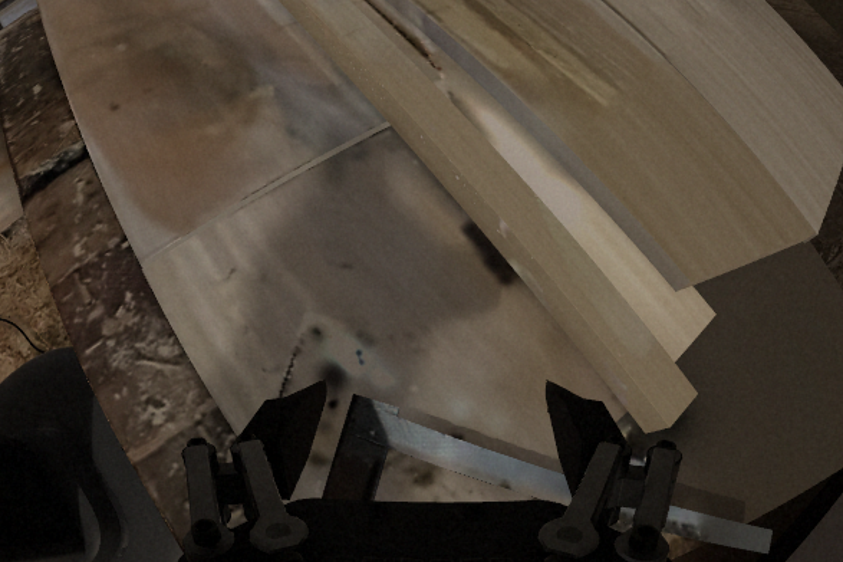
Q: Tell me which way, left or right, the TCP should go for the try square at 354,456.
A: left
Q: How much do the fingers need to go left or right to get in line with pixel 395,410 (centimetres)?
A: left: 2.4 cm
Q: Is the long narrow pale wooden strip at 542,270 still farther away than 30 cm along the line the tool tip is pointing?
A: no
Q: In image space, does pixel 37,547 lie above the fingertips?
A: no
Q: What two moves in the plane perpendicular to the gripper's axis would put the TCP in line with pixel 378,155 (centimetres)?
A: left: 4.5 cm / up: 8.7 cm
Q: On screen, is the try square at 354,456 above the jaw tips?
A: no
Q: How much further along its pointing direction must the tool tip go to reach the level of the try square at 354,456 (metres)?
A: 0.061 m
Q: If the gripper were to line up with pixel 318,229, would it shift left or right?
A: left
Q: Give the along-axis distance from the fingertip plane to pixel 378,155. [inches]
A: 7.8 in
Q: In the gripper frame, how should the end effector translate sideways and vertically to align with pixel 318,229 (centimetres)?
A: left: 8.1 cm / up: 3.8 cm
